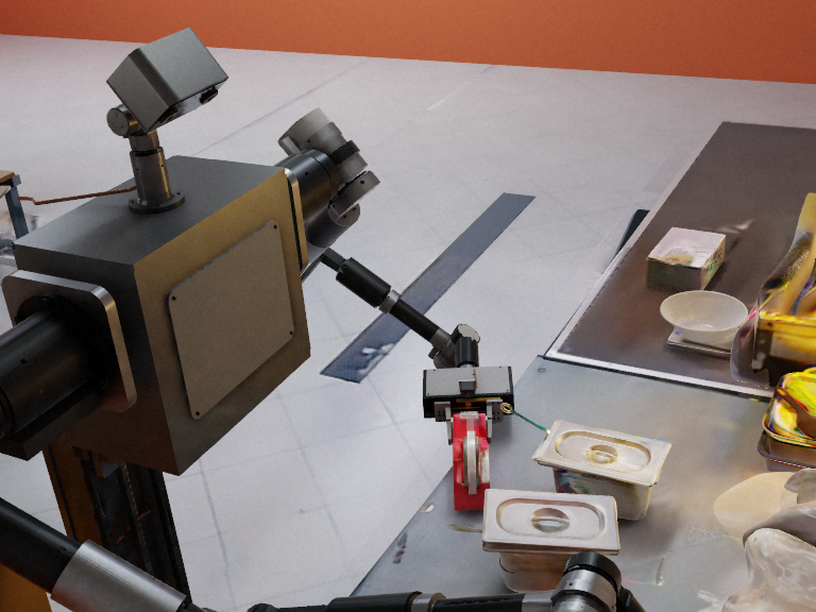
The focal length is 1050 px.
Q1. Is the round container small enough across to fit a 0.07 meters opening? Yes or no?
A1. No.

Q2. Work out how far the carton at (669, 268) is from the red tape dispenser at (472, 441). Answer in meters. Leave out the unit.
A2. 0.8

Q3. Give me the direct distance from the steel pan lid at (562, 529) to the round container at (691, 318). Answer in meters. Leave out the unit.
A3. 0.8

